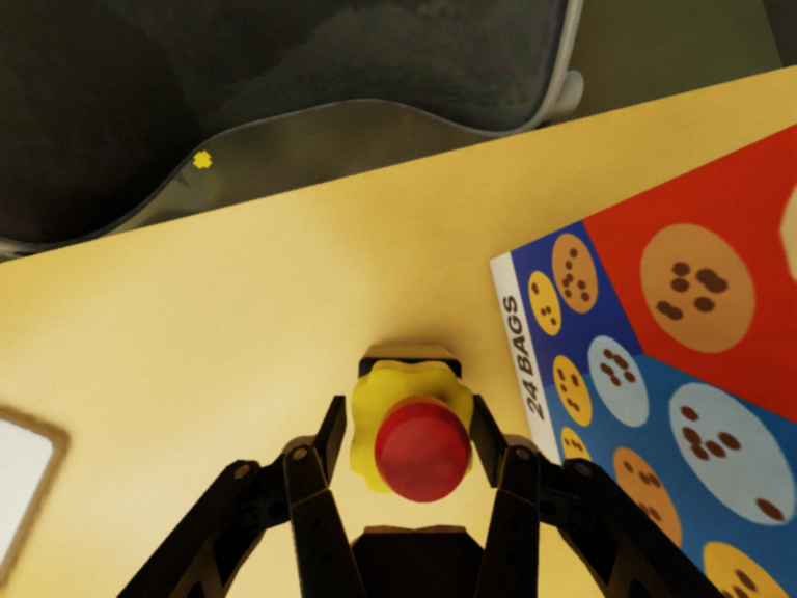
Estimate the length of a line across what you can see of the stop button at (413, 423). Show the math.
Real size ≈ 5.9 cm
Edge pixels: (354, 422), (470, 424)
Size in pixels = √((470 − 354)² + (424 − 422)²) = 116 px
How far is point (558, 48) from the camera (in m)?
0.176
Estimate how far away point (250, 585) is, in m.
0.198
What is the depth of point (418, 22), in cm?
18.0
